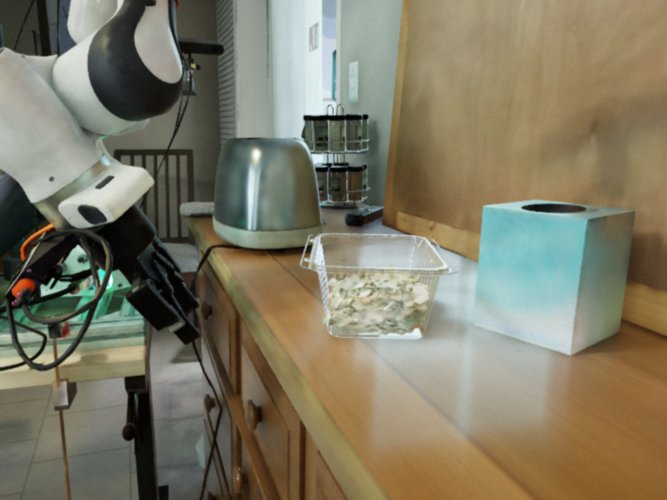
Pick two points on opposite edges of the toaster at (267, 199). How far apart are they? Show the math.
Actual size ≈ 18.4 cm
Endpoints: (267, 138), (267, 250)
Size in the image = 250 - 138 = 112 px
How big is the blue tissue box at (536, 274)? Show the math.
Actual size ≈ 14.9 cm
Endpoints: (477, 268), (625, 285)
Size in the image = sqrt((625 - 477)^2 + (285 - 268)^2) = 149 px
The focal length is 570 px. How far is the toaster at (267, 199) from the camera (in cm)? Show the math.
Depth = focal length * actual size / size in the image = 570 * 18.4 / 112 = 93.6 cm
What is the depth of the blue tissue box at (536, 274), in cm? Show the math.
Depth = focal length * actual size / size in the image = 570 * 14.9 / 149 = 57.0 cm
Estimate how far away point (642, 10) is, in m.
0.619
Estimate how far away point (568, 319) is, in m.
0.533
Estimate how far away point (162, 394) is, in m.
2.354
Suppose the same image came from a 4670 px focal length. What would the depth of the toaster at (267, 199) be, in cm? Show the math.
Depth = focal length * actual size / size in the image = 4670 * 18.4 / 112 = 767.2 cm
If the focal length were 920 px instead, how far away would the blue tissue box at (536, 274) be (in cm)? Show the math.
Depth = focal length * actual size / size in the image = 920 * 14.9 / 149 = 92.0 cm
